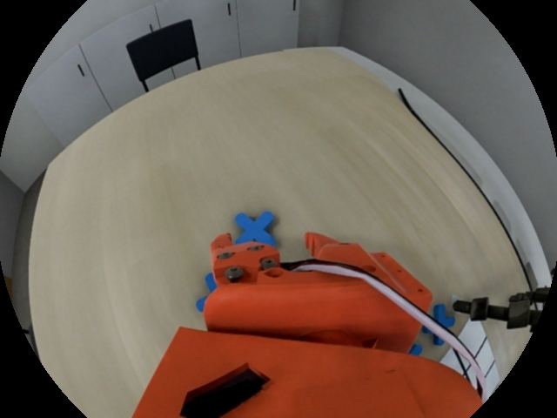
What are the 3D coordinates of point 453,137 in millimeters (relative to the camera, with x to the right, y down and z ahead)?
(454, -186, 336)

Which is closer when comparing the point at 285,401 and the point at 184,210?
the point at 285,401

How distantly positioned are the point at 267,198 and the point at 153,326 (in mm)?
179

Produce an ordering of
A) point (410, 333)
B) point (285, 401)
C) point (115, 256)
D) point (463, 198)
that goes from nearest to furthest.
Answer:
point (285, 401) < point (410, 333) < point (115, 256) < point (463, 198)

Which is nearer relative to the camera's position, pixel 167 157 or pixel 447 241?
pixel 447 241

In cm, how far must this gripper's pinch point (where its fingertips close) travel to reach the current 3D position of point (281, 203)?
6.8

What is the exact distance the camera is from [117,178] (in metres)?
0.22

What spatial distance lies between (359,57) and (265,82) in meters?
0.52

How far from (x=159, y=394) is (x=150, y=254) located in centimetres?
19.5

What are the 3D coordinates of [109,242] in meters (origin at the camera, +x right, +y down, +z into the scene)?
(-0.210, 0.042, 0.175)

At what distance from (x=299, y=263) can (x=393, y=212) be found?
7.52 inches

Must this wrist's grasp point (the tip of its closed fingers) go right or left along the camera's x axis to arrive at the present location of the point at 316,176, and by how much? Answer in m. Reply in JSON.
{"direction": "right", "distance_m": 0.040}

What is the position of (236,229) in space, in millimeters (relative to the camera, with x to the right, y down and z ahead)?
(-41, 20, 188)

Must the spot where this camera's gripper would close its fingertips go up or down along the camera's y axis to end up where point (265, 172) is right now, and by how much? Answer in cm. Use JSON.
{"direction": "up", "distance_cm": 6.2}

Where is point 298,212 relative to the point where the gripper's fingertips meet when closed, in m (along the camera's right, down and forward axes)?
(0.017, -0.017, 0.059)

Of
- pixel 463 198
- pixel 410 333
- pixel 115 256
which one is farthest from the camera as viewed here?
pixel 463 198

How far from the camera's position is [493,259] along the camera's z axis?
0.16 metres

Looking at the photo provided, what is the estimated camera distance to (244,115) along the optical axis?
27.5 cm

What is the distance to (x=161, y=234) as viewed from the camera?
0.18 meters

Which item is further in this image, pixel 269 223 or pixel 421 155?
pixel 421 155

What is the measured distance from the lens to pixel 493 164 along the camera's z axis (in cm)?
30.9

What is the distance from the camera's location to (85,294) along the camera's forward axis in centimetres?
14.0

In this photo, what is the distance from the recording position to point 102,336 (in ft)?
0.40

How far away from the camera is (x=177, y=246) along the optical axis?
17.8cm

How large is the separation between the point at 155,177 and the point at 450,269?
39.1cm

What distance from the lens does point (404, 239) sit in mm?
182

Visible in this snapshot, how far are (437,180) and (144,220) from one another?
402mm
